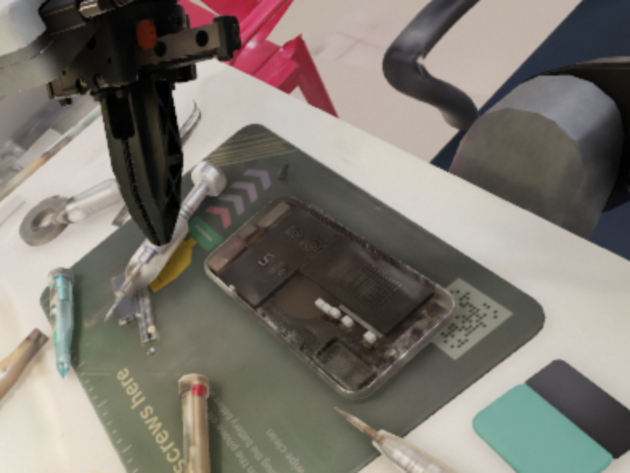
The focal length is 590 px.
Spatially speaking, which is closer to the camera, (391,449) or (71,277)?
(391,449)

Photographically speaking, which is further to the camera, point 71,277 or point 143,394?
point 71,277

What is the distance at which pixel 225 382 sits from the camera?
1.001ft

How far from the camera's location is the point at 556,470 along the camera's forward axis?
233 mm

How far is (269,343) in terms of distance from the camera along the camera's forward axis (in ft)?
1.033

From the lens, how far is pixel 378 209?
358 millimetres

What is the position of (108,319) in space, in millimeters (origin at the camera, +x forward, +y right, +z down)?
(364, -136, 53)

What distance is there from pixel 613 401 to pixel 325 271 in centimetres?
14.4

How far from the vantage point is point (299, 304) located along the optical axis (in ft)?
1.065

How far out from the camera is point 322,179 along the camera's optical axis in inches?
15.37

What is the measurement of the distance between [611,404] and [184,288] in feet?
0.752

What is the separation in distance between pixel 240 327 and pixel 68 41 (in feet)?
0.564

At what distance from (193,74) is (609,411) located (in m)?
0.231

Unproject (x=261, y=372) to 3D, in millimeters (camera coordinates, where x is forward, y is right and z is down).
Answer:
(303, -30, 72)

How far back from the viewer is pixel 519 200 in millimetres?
405

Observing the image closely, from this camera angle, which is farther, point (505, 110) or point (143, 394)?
point (505, 110)

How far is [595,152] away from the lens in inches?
15.37
